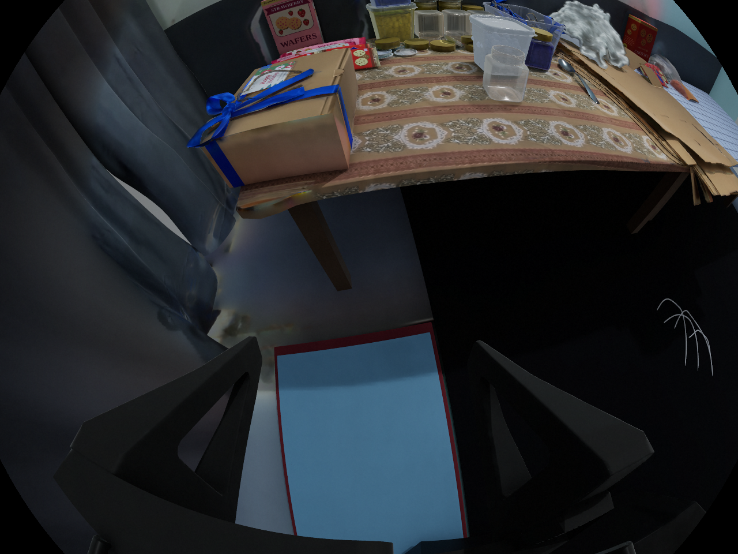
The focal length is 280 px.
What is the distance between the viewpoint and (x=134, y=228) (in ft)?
1.344

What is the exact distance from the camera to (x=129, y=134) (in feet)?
1.107

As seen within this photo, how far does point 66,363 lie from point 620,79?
124.1cm

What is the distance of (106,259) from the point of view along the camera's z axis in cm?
32.8

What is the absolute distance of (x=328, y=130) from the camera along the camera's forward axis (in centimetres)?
27.2

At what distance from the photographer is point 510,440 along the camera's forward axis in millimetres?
83

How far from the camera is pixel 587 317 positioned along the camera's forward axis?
1.749 feet

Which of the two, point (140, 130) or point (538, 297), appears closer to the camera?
point (140, 130)

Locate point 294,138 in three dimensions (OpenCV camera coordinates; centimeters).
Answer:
(-8.2, -15.3, 27.9)

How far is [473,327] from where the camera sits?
57.6 centimetres

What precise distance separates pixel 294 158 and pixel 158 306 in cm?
38.1

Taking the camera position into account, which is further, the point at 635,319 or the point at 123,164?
the point at 635,319

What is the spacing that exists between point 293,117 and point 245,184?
128 millimetres

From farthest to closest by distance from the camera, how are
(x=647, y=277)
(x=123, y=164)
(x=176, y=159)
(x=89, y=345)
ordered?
(x=647, y=277) > (x=176, y=159) > (x=123, y=164) > (x=89, y=345)

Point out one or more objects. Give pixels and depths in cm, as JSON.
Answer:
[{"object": "brown gift box", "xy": [319, 97], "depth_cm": 27.3}, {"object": "white cotton stuffing", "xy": [591, 48], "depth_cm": 39.2}, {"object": "flattened cardboard", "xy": [631, 90], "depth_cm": 35.8}, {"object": "small clear jar", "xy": [499, 82], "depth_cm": 32.7}]

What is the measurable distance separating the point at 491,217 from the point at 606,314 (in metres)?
0.400

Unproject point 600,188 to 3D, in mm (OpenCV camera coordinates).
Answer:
(762, -289, 683)

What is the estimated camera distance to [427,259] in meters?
0.663
